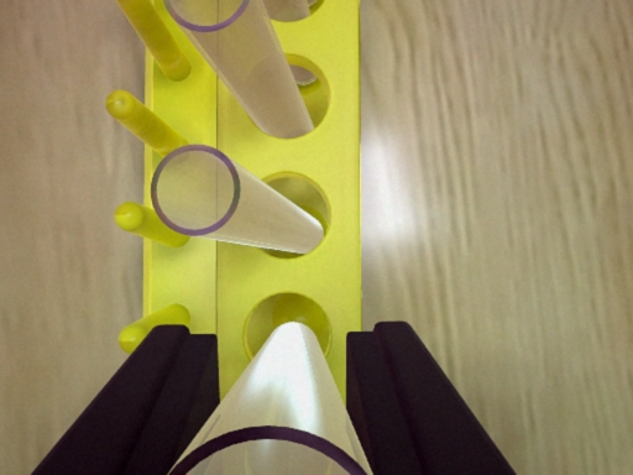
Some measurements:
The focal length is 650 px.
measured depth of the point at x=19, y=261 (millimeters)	256
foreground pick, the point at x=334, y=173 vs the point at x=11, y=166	point at x=334, y=173
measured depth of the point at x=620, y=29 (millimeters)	267
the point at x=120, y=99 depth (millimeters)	180
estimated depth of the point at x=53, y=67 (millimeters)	260
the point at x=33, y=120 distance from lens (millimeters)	259
